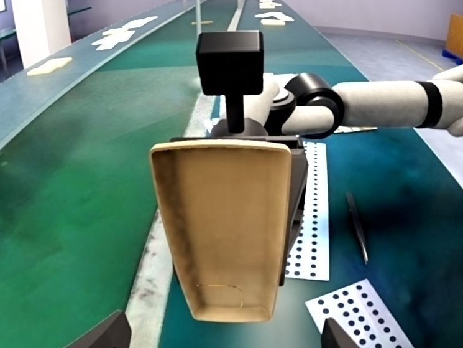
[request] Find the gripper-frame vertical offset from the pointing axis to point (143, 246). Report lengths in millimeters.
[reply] 136 mm down
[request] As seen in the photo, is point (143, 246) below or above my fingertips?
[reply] above
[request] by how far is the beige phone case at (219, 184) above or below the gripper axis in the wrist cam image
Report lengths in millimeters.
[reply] 42 mm up
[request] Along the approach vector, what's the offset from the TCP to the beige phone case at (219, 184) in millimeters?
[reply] 43 mm
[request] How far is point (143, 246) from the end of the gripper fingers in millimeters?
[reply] 293 mm
